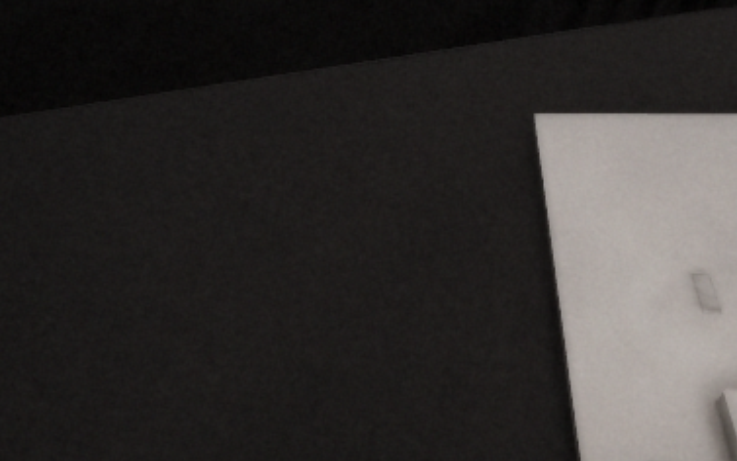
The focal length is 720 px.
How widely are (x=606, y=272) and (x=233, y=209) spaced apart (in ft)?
0.547

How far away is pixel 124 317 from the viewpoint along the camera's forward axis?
0.297 m

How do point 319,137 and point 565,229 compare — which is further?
point 319,137

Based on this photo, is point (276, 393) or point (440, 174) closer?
point (276, 393)

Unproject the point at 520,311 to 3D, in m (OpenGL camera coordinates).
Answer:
(0.061, -0.032, -0.283)

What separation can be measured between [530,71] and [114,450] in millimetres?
273

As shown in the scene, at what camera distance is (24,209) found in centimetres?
34.3

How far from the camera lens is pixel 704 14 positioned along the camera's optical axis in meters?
0.416

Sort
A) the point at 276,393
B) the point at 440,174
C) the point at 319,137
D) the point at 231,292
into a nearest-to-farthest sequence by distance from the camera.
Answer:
the point at 276,393 → the point at 231,292 → the point at 440,174 → the point at 319,137

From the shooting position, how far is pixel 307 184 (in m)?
0.341

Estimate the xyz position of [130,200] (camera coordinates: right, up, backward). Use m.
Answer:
(-0.108, 0.014, -0.342)

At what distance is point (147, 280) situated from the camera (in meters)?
0.309

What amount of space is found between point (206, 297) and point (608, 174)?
0.185 m

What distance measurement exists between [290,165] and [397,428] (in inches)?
5.82

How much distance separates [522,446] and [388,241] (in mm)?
108

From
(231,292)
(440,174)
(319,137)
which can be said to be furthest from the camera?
(319,137)

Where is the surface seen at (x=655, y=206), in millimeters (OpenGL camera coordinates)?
(127, 11, -307)

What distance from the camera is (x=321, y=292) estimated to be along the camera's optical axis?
298mm

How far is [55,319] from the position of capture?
0.983 feet

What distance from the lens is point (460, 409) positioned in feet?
0.843

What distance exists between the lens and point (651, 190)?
0.313 metres

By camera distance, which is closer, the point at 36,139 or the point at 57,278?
the point at 57,278

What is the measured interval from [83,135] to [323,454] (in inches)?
8.53
